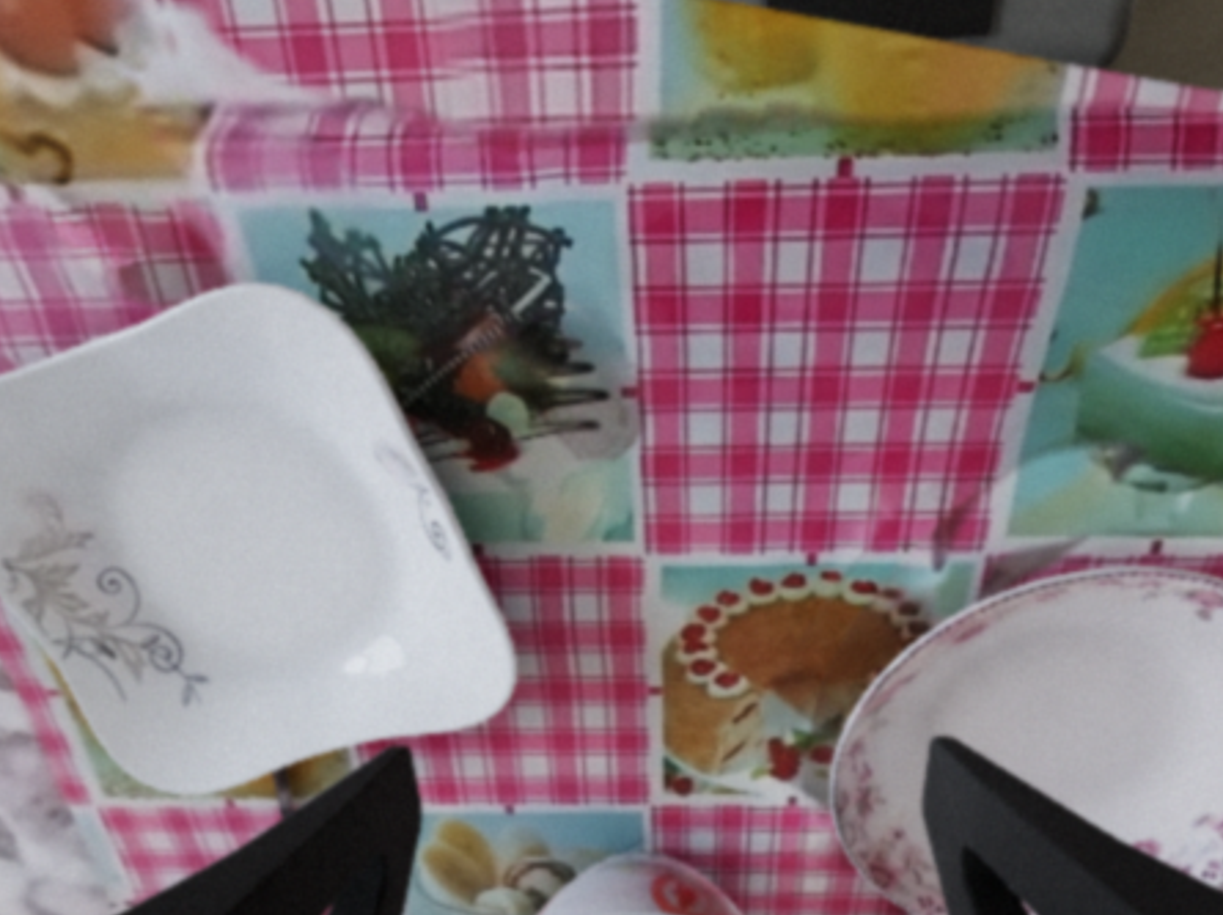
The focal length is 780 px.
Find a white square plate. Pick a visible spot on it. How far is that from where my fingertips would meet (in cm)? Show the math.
Where the fingertips would meet: at (668, 777), depth ≈ 11.5 cm
White square plate: at (309, 616), depth ≈ 29.5 cm
Forward = object depth - fingertip depth = 29.5 - 11.5 = 18.0 cm
Right of the fingertips ≈ -13.1 cm
Down from the fingertips ≈ 0.2 cm
Total distance = √(forward² + right² + down²) = √(18.0² + (-13.1)² + 0.2²) = 22.3 cm
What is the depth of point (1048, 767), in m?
0.318
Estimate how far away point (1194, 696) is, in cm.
29.8
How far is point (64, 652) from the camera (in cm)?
28.4
